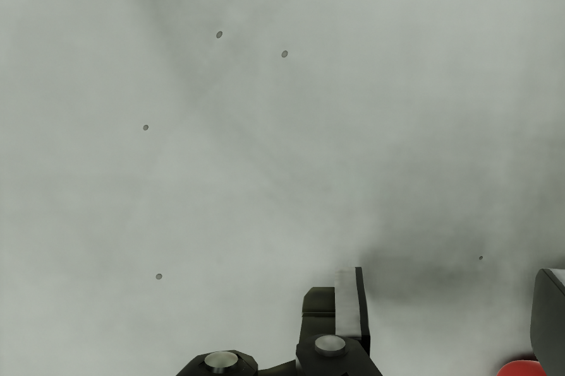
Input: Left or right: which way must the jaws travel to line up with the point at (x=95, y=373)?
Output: Left
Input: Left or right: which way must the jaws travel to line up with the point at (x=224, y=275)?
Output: Left
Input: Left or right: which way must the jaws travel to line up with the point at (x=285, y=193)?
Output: Left
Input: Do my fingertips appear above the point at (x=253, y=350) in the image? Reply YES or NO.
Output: YES
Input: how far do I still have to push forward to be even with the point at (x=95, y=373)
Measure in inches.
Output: 0.8 inches
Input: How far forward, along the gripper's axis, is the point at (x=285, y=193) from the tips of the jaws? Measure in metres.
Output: 0.008 metres
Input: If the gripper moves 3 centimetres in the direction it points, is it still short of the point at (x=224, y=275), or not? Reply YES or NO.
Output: NO
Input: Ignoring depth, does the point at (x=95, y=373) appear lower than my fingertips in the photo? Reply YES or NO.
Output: YES
